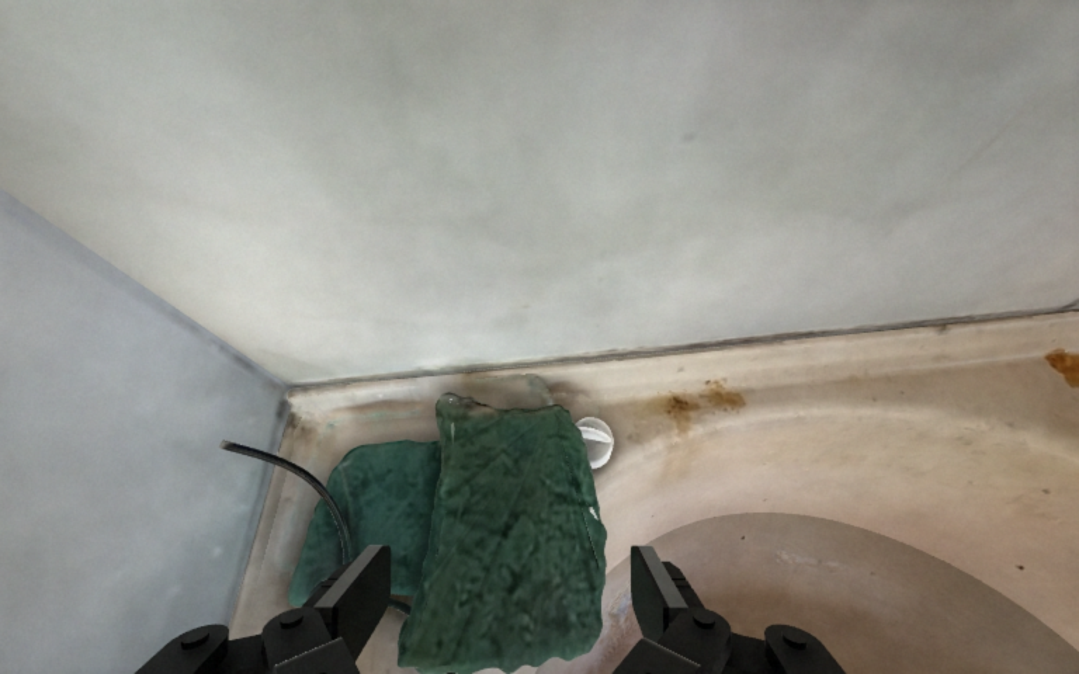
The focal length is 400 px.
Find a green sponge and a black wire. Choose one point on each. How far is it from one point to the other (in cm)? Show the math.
Green sponge: at (538, 587), depth ≈ 15.9 cm
Black wire: at (262, 457), depth ≈ 15.9 cm
Offset across the image ≈ 12.3 cm
Depth offset = 15.9 − 15.9 = 0.0 cm
Distance = √(offset across the image² + depth offset²) = √(12.3² + 0.0²) = 12.3 cm
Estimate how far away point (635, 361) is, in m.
0.23
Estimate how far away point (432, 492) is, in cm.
19.7
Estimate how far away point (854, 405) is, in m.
0.23
